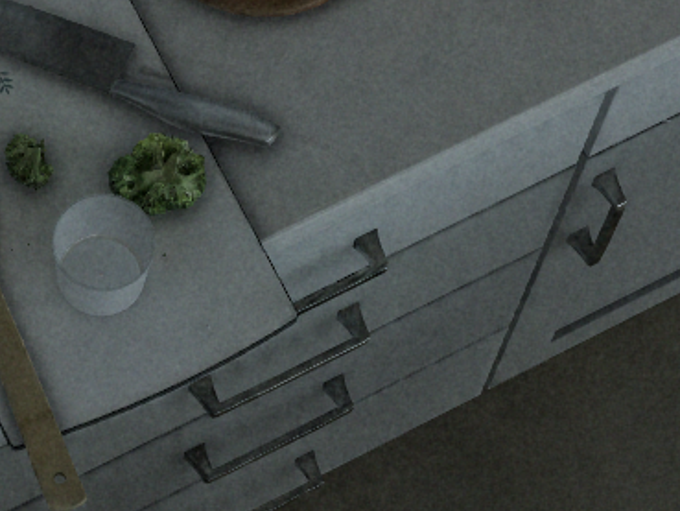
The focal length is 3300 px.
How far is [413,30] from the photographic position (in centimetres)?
232.9

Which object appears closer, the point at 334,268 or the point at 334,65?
the point at 334,65

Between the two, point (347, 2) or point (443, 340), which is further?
point (443, 340)

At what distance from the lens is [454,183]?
2.437m

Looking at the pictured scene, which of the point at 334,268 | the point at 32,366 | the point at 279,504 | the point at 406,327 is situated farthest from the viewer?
the point at 279,504

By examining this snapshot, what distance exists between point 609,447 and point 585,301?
250 mm

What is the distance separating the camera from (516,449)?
3219mm

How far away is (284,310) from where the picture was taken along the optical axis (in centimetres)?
223.8

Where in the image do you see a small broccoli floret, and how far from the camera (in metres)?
(26, 157), 2.233 metres

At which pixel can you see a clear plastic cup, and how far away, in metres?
(113, 264), 2.236 metres

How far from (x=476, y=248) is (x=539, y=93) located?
330mm

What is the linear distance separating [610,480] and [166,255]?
1.067m

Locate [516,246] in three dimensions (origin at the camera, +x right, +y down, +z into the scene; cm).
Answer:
(14.4, -0.8, 269.1)

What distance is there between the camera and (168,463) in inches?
107.86

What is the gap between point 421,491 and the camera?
319.5 centimetres

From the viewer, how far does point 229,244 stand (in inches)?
88.63

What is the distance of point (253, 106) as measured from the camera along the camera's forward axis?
7.538 ft

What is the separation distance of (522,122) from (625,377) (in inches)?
37.81

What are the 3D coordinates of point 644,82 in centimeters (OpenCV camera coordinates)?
(22.6, -12.9, 245.6)

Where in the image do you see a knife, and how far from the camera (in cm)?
[0,34], 228.5 cm
